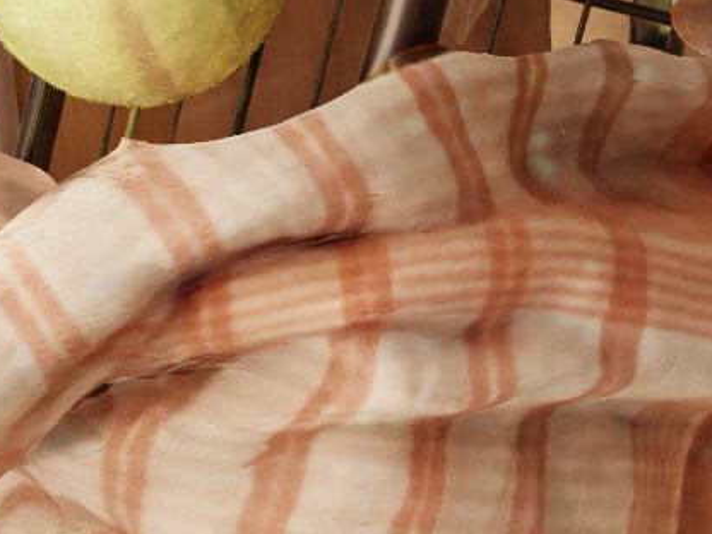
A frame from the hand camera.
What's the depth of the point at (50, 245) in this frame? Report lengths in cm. 30.7cm
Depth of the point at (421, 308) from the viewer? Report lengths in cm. 32.4cm
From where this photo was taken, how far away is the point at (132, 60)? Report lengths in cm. 33.5cm
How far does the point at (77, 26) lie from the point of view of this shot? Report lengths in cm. 33.0cm
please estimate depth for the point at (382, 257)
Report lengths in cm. 32.5cm
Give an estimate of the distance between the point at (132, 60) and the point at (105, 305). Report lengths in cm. 5.4cm
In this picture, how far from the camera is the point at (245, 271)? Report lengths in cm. 32.1cm
